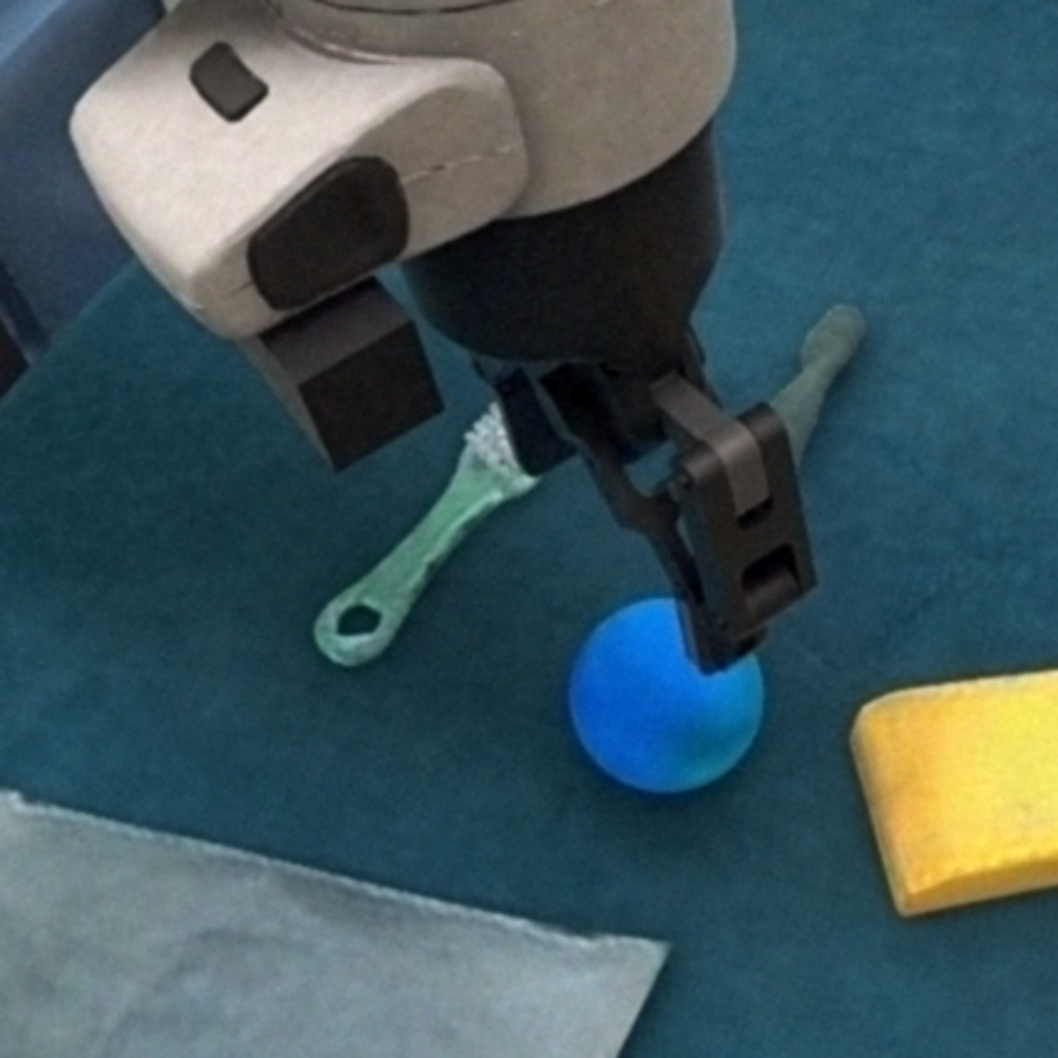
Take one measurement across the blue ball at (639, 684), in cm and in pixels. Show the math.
Physical size ≈ 6.2 cm
Edge pixels: (584, 645), (740, 757)
Size in pixels = √((740 − 584)² + (757 − 645)²) = 192 px
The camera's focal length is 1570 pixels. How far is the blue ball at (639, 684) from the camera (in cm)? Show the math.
Depth = focal length × physical size / size in pixels = 1570 × 6.2 / 192 = 50.7 cm
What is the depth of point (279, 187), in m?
0.273
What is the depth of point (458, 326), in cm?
34.1
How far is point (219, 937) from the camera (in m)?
0.504
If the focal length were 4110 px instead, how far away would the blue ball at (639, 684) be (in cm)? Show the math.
Depth = focal length × physical size / size in pixels = 4110 × 6.2 / 192 = 132.7 cm
